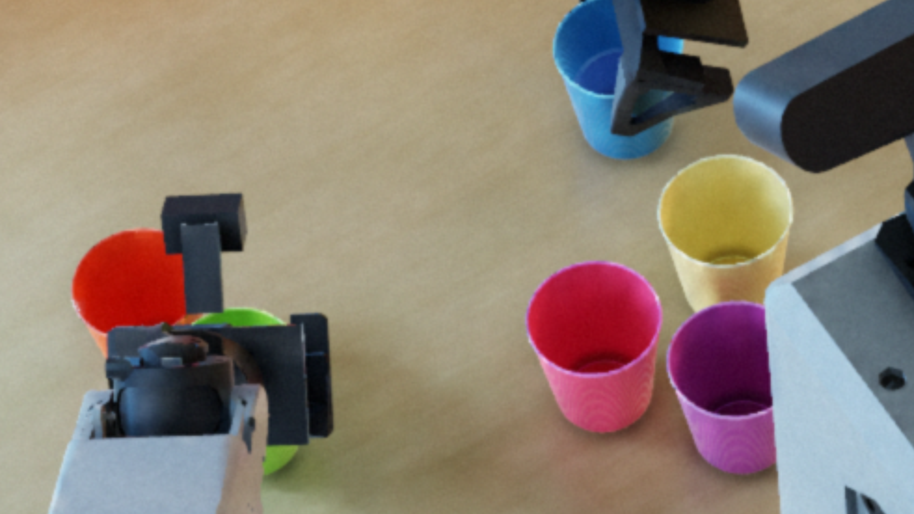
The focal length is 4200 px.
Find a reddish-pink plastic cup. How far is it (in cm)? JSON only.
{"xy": [585, 311], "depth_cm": 238.4}
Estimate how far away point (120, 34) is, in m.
2.591
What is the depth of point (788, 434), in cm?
161.3
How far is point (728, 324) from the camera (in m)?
2.340
